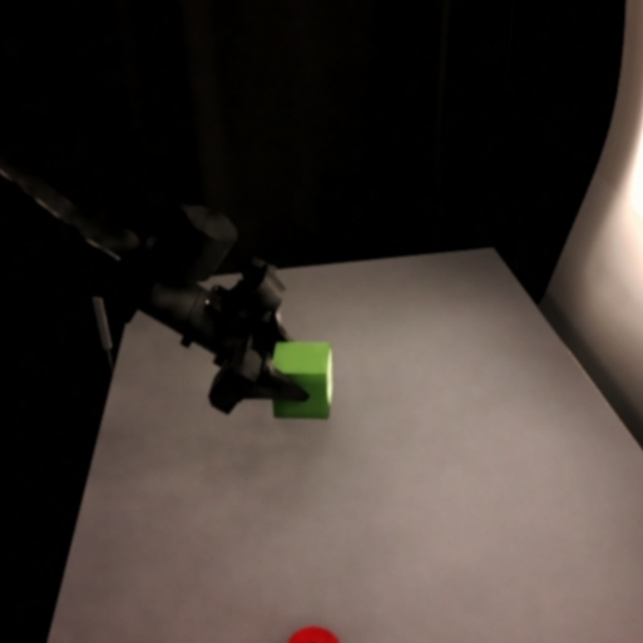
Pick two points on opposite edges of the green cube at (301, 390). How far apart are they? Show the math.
Actual size ≈ 8.4 cm
Opposite edges: (301, 418), (303, 342)
Size in the image = √((303 - 301)² + (418 - 342)²) = 76 px
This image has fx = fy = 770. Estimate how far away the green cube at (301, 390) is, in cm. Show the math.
Depth = focal length · actual size / size in the image = 770 · 8.4 / 76 = 85.1 cm
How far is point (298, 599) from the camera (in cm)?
68.1
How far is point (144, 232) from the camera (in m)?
0.815
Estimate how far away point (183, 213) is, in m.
0.751
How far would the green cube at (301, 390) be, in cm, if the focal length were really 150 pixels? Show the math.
Depth = focal length · actual size / size in the image = 150 · 8.4 / 76 = 16.6 cm
